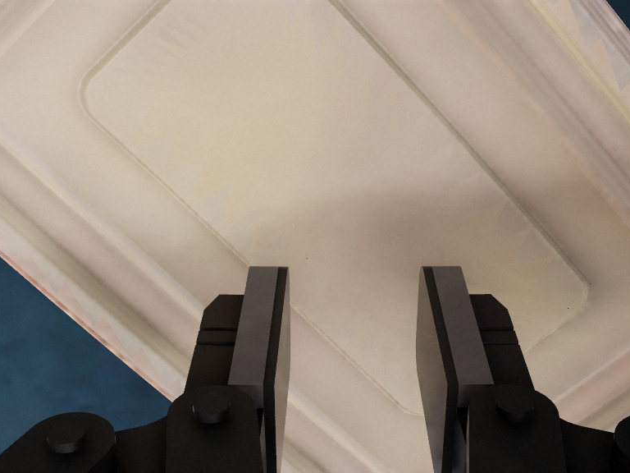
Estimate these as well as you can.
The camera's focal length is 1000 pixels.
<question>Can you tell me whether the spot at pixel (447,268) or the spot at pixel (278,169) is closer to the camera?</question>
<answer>The spot at pixel (447,268)</answer>
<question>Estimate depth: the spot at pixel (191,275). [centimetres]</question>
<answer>21.6 cm</answer>
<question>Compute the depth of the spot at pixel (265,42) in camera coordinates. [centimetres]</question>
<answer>19.1 cm</answer>
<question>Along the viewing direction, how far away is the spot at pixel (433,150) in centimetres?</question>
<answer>20.0 cm</answer>
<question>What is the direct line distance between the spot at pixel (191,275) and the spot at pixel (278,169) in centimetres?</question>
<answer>3.2 cm</answer>
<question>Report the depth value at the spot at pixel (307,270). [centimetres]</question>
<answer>21.3 cm</answer>
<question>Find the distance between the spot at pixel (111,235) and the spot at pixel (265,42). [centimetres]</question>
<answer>5.5 cm</answer>
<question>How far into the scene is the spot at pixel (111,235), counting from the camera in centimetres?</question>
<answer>21.3 cm</answer>
